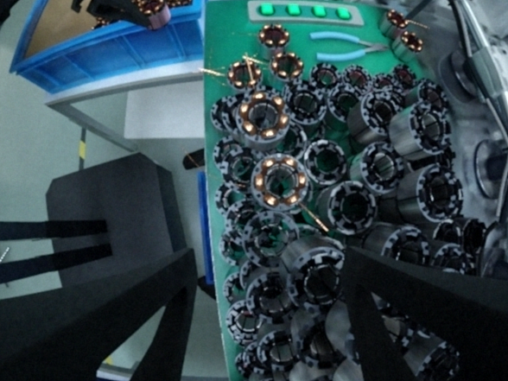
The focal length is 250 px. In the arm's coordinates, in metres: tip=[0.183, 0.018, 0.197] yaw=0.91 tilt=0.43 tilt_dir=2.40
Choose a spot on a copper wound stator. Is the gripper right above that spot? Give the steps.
Copper wound stator: pixel (283, 161)
Where the gripper would land: (256, 232)
Error right in the picture ≈ 0.014 m
Error up in the picture ≈ 0.050 m
Picture right, in the arm's axes = (cos(yaw), sin(yaw)) = (cos(0.91), sin(0.91)) = (0.614, 0.790)
Picture up, in the arm's axes = (-sin(yaw), cos(yaw)) = (-0.790, 0.614)
Move = error right × picture right + error up × picture up = 0.014 × (0.614, 0.790) + 0.050 × (-0.790, 0.614) = (-0.031, 0.042) m
Goal = tip + move = (0.183, 0.018) + (-0.031, 0.042) = (0.152, 0.060) m
Length of the move = √((-0.031)² + 0.042²) = 0.052 m
Lined up (within 0.02 m)? 0.052 ≥ 0.02, so no
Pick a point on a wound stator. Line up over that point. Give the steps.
Wound stator: pixel (405, 41)
Where the gripper would land: (256, 232)
Error right in the picture ≈ 0.194 m
Error up in the picture ≈ 0.232 m
Picture right, in the arm's axes = (cos(yaw), sin(yaw)) = (cos(0.91), sin(0.91)) = (0.614, 0.790)
Picture up, in the arm's axes = (-sin(yaw), cos(yaw)) = (-0.790, 0.614)
Move = error right × picture right + error up × picture up = 0.194 × (0.614, 0.790) + 0.232 × (-0.790, 0.614) = (-0.064, 0.296) m
Goal = tip + move = (0.183, 0.018) + (-0.064, 0.296) = (0.119, 0.314) m
Length of the move = √((-0.064)² + 0.296²) = 0.303 m
Lined up before the move (within 0.02 m)? 0.303 ≥ 0.02, so no
